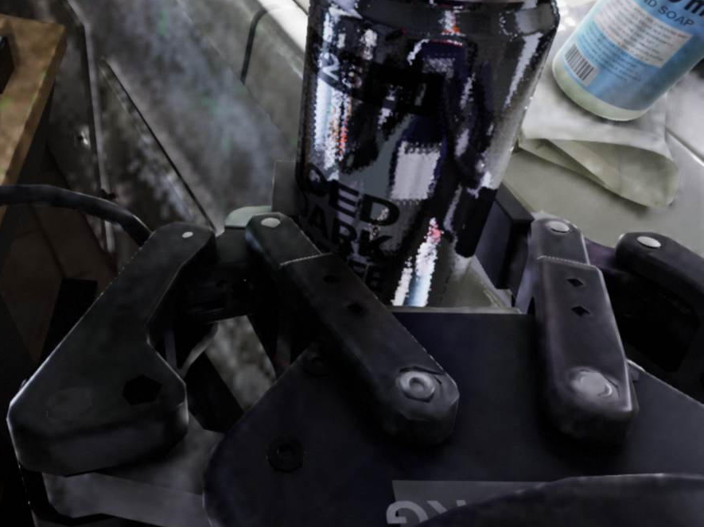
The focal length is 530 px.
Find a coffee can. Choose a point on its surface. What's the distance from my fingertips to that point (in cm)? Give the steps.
Where the fingertips would meet: at (378, 186), depth ≈ 17.4 cm
Coffee can: at (380, 74), depth ≈ 10.9 cm
Forward = object depth - fingertip depth = 10.9 - 17.4 = -6.5 cm
Right of the fingertips ≈ -0.9 cm
Down from the fingertips ≈ -2.3 cm
Distance = √(forward² + right² + down²) = √((-6.5)² + (-0.9)² + (-2.3)²) = 7.0 cm
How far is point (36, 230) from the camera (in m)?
1.194
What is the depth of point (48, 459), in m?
0.072
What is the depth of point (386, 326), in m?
0.086
